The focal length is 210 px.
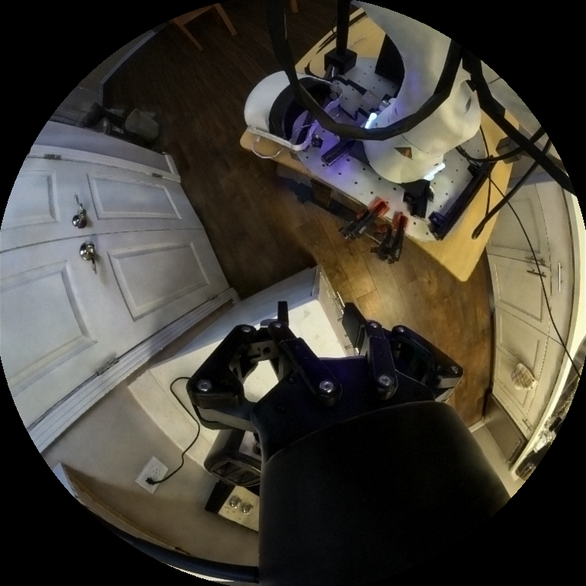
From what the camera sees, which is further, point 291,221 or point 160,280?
point 291,221

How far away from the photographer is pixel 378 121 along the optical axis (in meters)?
0.24

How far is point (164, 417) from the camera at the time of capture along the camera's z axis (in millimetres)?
525

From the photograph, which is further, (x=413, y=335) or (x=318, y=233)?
(x=318, y=233)

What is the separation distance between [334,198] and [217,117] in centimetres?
112.4

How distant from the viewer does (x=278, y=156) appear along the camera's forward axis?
15.82 inches

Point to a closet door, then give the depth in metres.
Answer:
(117,289), 0.567 metres

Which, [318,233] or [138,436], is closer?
[138,436]

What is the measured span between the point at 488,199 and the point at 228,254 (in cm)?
140.1

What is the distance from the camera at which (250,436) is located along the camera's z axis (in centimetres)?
38.8

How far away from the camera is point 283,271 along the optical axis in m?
1.35

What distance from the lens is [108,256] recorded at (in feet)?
1.84

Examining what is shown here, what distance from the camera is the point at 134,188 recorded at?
2.550ft

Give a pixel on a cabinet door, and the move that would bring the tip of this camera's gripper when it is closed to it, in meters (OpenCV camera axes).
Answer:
(521, 334), offset (1.557, 0.271, 0.592)

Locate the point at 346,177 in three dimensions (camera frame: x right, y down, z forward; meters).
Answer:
(0.116, -0.248, 0.386)

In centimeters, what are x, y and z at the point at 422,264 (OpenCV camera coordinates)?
(87.0, -19.2, 119.3)

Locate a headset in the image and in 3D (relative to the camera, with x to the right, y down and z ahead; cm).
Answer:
(268,102), at (-5.0, -38.0, 28.6)

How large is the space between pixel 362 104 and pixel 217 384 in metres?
0.58

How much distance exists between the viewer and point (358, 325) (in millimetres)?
139

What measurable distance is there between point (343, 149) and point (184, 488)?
1.10 m
